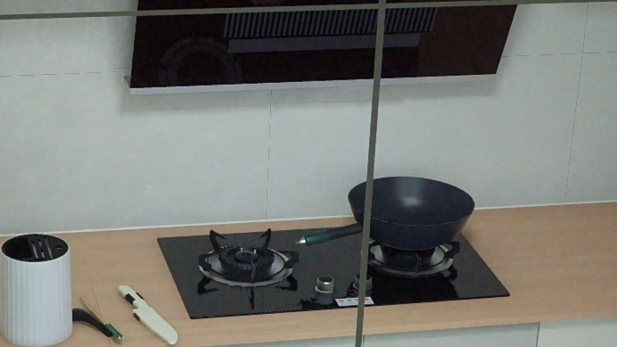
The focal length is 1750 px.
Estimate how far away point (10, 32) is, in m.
3.973
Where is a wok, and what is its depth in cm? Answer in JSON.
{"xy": [397, 202], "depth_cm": 422.5}
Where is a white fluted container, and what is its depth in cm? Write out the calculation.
Pixel: (48, 320)
Edge pixels: (36, 233), (36, 346)
Size in the image = 346 − 233 = 113 px
Real size ≈ 24.1 cm
Distance from the camera = focal length × real size ÷ size in the image = 1750 × 24.1 ÷ 113 = 373.2 cm
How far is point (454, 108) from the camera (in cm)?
431.1
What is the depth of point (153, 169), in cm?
419.6
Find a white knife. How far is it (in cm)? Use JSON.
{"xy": [123, 289], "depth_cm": 390.4}
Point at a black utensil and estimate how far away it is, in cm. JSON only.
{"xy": [86, 317], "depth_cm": 376.7}
